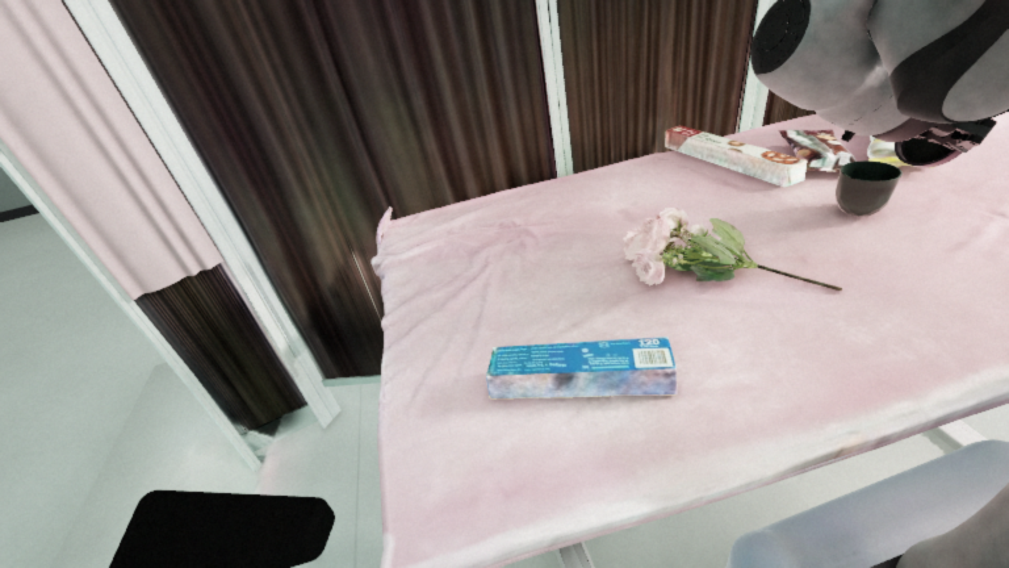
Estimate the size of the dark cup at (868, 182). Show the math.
Actual size ≈ 9.4 cm
Opposite edges: (860, 216), (873, 161)
Size in the image = √((873 - 860)² + (216 - 161)²) = 57 px
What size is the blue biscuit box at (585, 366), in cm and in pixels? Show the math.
Actual size ≈ 21.1 cm
Opposite edges: (487, 369), (676, 365)
Size in the image = √((676 - 487)² + (369 - 365)²) = 189 px
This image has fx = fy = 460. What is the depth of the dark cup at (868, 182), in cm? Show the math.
Depth = focal length · actual size / size in the image = 460 · 9.4 / 57 = 75.9 cm
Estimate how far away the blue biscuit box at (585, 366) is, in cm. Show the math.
Depth = focal length · actual size / size in the image = 460 · 21.1 / 189 = 51.4 cm
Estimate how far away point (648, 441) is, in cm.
47.8
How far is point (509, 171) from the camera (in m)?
1.046
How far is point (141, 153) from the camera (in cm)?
93.6
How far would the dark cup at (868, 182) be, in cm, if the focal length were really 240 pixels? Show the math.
Depth = focal length · actual size / size in the image = 240 · 9.4 / 57 = 39.6 cm
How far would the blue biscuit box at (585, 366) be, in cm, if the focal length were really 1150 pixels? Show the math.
Depth = focal length · actual size / size in the image = 1150 · 21.1 / 189 = 128.4 cm
